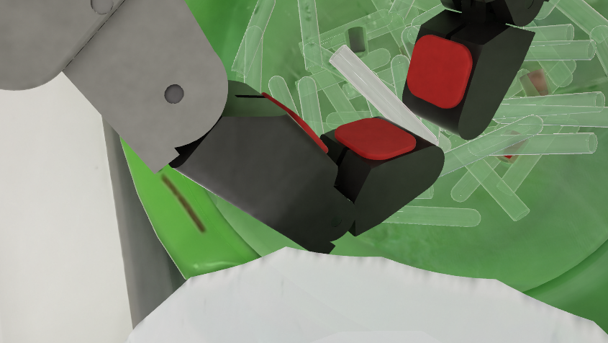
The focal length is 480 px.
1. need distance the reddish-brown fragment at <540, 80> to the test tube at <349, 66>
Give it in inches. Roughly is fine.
5 inches
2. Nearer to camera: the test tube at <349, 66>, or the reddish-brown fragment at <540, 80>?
the test tube
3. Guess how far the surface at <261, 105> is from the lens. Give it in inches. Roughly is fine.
7 inches
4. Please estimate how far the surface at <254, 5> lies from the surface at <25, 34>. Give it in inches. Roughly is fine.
9 inches
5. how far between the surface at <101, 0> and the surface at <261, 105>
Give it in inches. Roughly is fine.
3 inches
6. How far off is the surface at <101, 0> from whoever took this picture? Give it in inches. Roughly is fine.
5 inches
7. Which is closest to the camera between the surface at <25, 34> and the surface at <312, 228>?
the surface at <25, 34>
